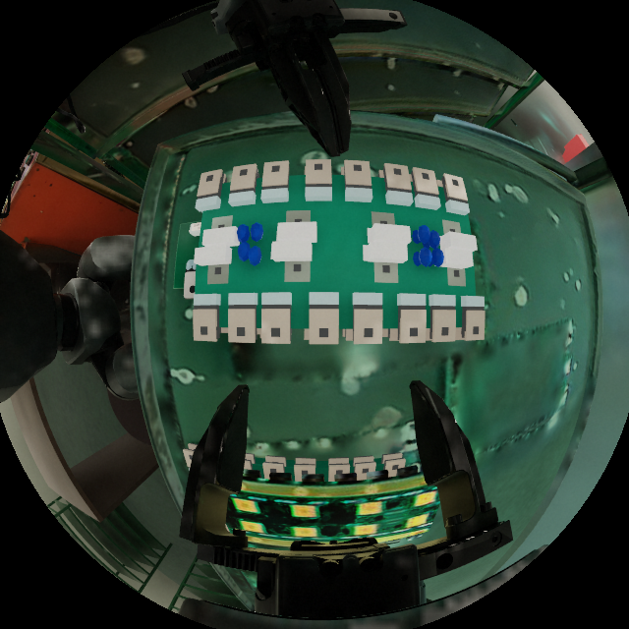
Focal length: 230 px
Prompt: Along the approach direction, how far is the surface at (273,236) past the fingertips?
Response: 0.055 metres

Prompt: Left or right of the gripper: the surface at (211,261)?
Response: Left

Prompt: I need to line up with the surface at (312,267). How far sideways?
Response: 0.010 metres to the left

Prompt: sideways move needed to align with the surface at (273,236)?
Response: 0.031 metres to the left

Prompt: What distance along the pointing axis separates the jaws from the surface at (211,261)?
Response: 0.040 metres

